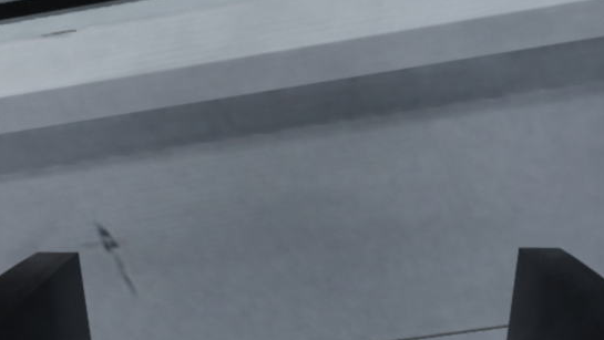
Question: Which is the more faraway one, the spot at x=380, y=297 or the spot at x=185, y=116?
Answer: the spot at x=380, y=297

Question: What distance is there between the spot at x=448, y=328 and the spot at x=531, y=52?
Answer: ~18.9 cm

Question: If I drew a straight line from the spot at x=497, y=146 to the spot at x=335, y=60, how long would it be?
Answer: ~10.0 cm

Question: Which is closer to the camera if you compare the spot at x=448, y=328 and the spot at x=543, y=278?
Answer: the spot at x=543, y=278

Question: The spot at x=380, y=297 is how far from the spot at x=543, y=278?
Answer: ~34.1 cm

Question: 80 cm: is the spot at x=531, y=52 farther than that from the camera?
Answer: nope

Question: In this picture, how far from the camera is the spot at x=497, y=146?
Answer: ~36.3 cm

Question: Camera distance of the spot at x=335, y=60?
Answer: ~32.3 cm

